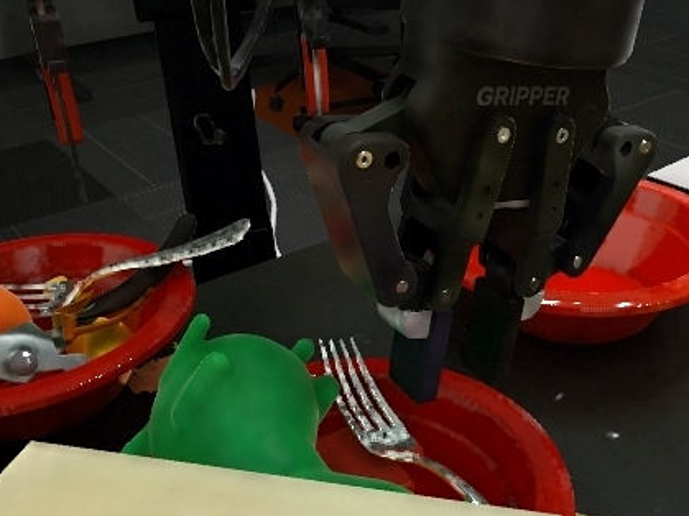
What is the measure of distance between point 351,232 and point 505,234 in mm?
70

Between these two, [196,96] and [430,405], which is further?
[196,96]

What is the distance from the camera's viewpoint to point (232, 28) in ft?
2.65

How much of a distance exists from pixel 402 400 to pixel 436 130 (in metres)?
0.17

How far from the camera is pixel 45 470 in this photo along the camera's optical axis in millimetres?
239

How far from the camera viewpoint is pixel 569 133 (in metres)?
0.30

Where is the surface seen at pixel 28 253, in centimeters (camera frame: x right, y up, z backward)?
(-18.4, 0.3, -56.0)

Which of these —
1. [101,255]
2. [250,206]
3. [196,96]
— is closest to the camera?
[101,255]

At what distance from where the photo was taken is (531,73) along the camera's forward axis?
0.29m

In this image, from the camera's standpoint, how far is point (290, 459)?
1.054 feet

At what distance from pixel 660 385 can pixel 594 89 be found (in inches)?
8.91

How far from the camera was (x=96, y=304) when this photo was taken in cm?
49.7

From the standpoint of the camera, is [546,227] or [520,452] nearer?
[546,227]

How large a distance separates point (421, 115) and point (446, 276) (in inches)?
2.26

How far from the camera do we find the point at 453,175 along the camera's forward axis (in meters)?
0.29

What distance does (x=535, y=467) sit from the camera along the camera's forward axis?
35.4 cm

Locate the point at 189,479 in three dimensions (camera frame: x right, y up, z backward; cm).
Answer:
(-3.7, -5.4, -23.1)
